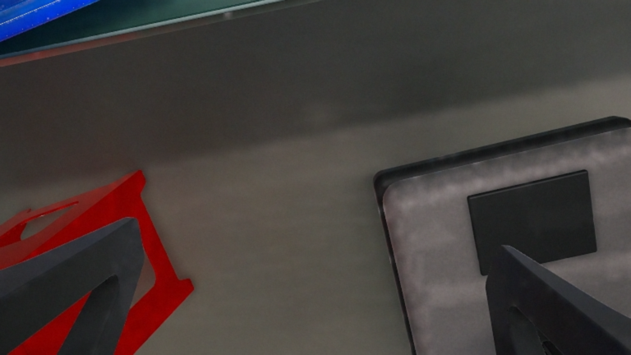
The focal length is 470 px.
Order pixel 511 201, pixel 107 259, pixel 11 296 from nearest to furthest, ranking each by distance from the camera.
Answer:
pixel 11 296, pixel 107 259, pixel 511 201

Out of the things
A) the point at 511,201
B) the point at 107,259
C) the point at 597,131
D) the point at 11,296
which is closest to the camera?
the point at 11,296

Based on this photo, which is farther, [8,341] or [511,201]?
[511,201]

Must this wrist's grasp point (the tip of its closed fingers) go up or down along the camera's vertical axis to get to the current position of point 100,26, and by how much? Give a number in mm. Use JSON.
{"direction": "up", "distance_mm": 88}

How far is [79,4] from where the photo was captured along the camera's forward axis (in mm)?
184

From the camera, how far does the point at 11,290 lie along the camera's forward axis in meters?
0.073

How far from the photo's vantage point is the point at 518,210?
78.6 cm

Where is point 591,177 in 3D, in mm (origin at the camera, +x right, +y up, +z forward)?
(458, 1, 776)

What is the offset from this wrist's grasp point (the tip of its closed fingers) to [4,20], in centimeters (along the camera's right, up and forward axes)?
(-12.3, 8.1, 6.6)

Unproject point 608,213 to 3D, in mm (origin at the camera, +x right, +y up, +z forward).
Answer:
(496, -60, 790)

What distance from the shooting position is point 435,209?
0.796m

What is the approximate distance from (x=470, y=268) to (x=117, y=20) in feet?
2.442

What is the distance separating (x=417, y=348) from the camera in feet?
2.920

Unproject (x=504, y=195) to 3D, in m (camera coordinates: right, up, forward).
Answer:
(0.315, -0.031, 0.780)

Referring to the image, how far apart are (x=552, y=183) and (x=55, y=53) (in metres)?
0.755

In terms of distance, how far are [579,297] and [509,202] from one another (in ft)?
2.465

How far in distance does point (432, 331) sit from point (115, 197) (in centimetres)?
64.2

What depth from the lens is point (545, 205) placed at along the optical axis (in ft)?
2.567

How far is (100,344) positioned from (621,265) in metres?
0.924

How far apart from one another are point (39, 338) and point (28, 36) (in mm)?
559

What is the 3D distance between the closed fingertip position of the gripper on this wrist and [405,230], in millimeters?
712

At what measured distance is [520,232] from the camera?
0.795 metres

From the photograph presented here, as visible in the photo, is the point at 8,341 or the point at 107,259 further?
the point at 107,259

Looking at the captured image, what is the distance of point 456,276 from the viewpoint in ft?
2.707

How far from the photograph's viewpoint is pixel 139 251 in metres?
0.118

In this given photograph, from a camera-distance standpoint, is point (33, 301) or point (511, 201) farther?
point (511, 201)

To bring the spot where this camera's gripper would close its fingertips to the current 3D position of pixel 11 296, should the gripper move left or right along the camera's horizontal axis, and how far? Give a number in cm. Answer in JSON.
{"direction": "left", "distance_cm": 4.7}
